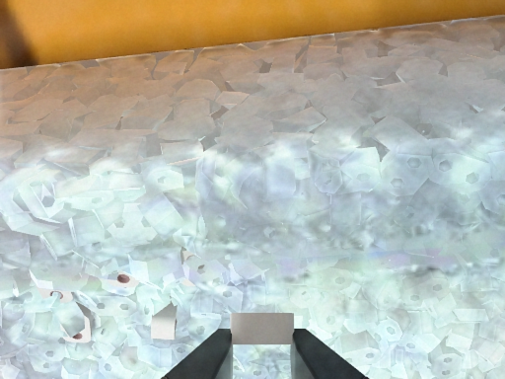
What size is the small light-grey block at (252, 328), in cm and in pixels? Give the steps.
True size ≈ 1.7 cm
Opposite edges: (229, 328), (293, 328)
Apparent size = 293 - 229 = 64 px
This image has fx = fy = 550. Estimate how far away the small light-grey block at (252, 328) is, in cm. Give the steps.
Depth = focal length · true size / apparent size = 550 · 1.7 / 64 = 14.6 cm
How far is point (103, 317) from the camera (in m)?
0.202
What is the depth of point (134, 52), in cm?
23.0
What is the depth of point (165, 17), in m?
0.220
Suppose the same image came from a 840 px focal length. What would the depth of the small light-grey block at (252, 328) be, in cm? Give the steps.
Depth = focal length · true size / apparent size = 840 · 1.7 / 64 = 22.3 cm
